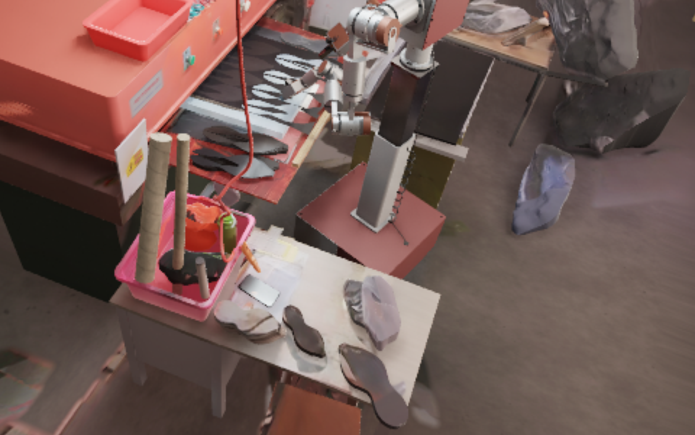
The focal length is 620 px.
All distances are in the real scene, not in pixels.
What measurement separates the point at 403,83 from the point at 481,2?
1.86m

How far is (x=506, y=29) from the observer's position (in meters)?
3.93

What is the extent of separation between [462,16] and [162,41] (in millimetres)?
1160

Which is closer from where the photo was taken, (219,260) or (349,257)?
(219,260)

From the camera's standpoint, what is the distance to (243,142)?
259.2 cm

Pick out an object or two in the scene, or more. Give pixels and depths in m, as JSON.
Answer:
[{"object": "red basket", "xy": [154, 12], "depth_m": 2.497}, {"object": "dark sole-shaped slab", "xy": [361, 361], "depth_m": 2.258}]

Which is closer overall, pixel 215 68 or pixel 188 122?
pixel 188 122

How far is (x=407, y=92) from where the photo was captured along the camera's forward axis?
2592 mm

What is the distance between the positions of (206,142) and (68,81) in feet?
2.02

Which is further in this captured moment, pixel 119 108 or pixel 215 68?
pixel 215 68

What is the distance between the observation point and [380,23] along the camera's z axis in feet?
6.65

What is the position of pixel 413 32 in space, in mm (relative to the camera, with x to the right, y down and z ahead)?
(244, -684, 2315)

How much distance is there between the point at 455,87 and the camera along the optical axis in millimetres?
3520

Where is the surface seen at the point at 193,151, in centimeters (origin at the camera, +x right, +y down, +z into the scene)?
(-63.0, -26.9, 253.9)

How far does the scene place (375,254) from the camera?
311.1 centimetres

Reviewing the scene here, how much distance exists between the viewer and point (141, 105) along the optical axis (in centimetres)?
232.9

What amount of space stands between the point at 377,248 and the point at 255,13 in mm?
1314

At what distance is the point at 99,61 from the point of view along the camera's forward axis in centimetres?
225.3
